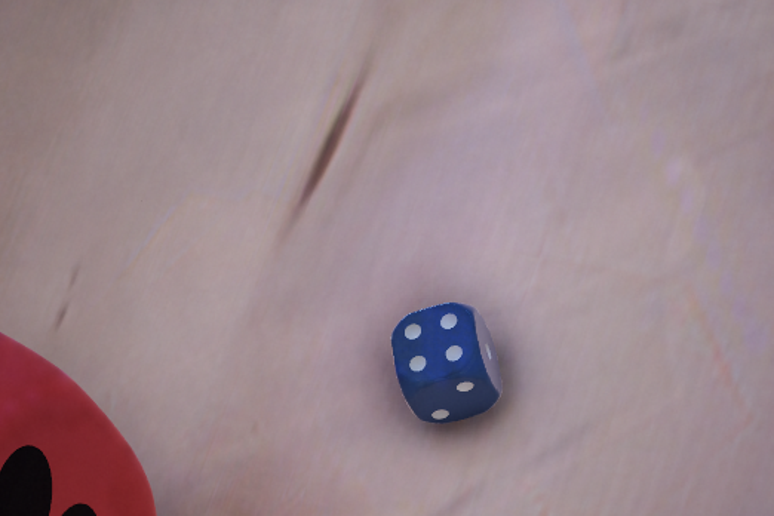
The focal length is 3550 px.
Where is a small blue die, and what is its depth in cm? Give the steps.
Location: (451, 390)
Endpoints: (432, 306), (460, 419)
Size in pixels = sqrt((460 - 432)^2 + (419 - 306)^2) = 116 px
True size: about 1.8 cm
Depth = focal length * true size / size in pixels = 3550 * 1.8 / 116 = 55.1 cm
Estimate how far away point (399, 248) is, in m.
0.581
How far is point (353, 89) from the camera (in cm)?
60.0
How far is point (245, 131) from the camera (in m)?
0.604
